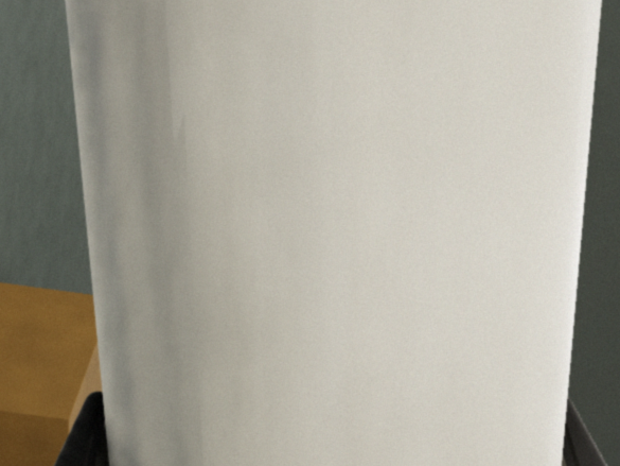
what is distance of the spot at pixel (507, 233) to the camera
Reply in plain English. The spot at pixel (507, 233) sits 10.5 cm from the camera.
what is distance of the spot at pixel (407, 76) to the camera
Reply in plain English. The spot at pixel (407, 76) sits 9.9 cm from the camera.
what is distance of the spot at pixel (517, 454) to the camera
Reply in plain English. The spot at pixel (517, 454) sits 10.9 cm from the camera.
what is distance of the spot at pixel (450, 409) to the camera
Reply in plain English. The spot at pixel (450, 409) sits 10.3 cm from the camera.
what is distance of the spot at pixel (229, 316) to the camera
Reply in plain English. The spot at pixel (229, 316) sits 10.2 cm from the camera.
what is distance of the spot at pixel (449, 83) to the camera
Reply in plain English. The spot at pixel (449, 83) sits 10.1 cm from the camera.
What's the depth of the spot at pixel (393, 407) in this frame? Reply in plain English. The spot at pixel (393, 407) appears at a camera distance of 10.1 cm.
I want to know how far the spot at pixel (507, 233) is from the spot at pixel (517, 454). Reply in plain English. The vector from the spot at pixel (507, 233) to the spot at pixel (517, 454) has a length of 2.4 cm.
